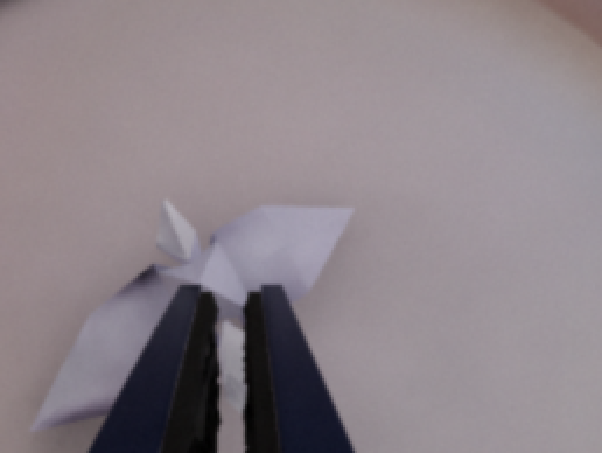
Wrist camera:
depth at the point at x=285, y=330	6.7 cm.
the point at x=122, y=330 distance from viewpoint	10.1 cm.
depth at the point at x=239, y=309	10.1 cm.
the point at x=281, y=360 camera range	5.7 cm.
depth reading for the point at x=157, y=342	6.2 cm.
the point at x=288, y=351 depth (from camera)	6.0 cm.
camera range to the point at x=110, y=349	10.0 cm.
